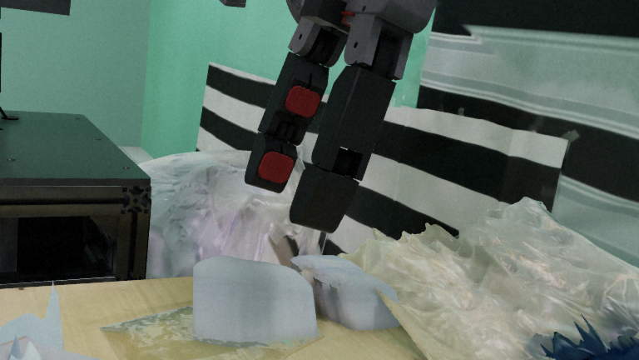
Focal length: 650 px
- Pixel (x=182, y=235) nearer to the lens than pixel (x=233, y=2)?
= no
- Pixel (x=333, y=91) nearer to the lens than pixel (x=108, y=143)?
= yes
- Pixel (x=17, y=122) nearer to the lens than pixel (x=195, y=258)?
= yes
